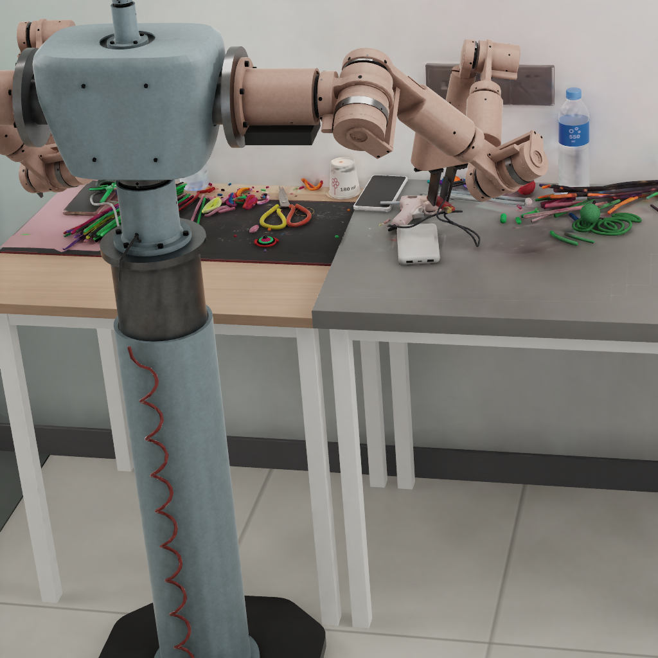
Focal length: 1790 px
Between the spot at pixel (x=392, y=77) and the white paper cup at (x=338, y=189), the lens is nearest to the spot at pixel (x=392, y=77).
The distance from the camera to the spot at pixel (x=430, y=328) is 11 ft.
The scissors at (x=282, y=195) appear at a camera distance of 12 ft.
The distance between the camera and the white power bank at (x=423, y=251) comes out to 11 ft.
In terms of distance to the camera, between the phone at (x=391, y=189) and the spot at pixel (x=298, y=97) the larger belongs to the phone at (x=391, y=189).
